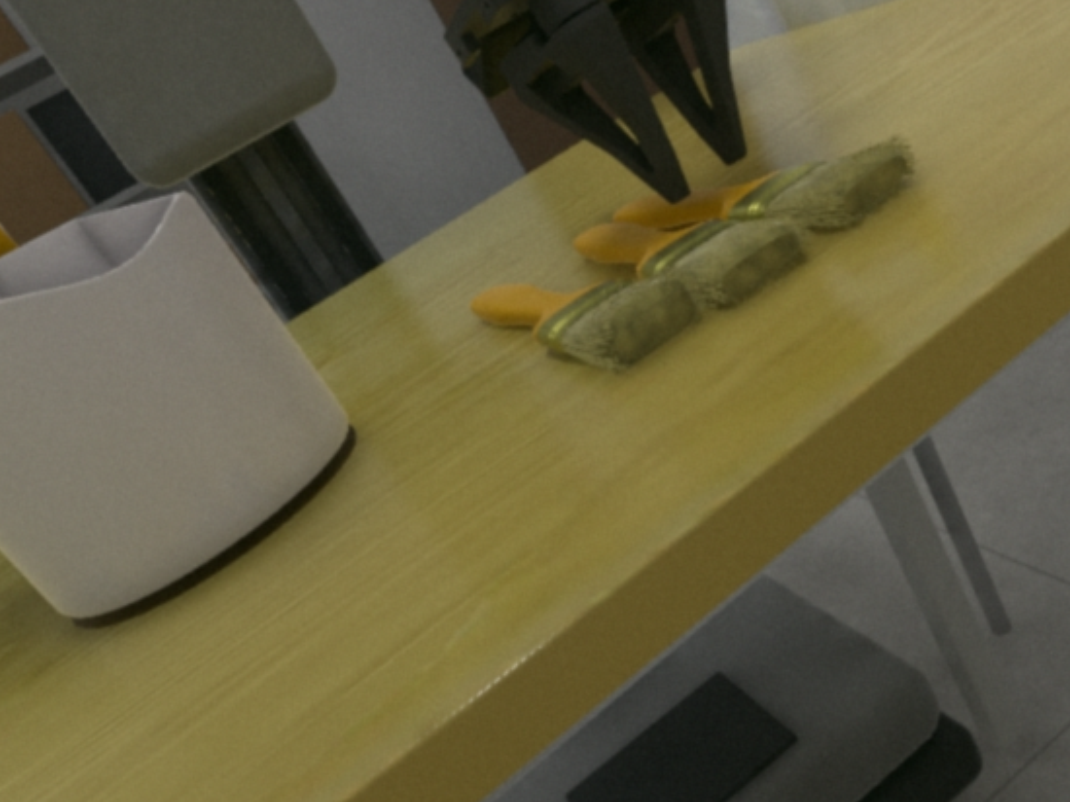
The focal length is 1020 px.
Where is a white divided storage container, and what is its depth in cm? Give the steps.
Location: (127, 347)
Edge pixels: (4, 256), (225, 568)
Size in the image = sqrt((225 - 4)^2 + (568 - 256)^2) = 382 px
True size: about 12.1 cm
Distance from the camera = focal length * true size / size in the image = 1020 * 12.1 / 382 = 32.3 cm
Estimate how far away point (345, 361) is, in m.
0.530
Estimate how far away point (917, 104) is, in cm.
42.1
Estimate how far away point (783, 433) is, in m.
0.233
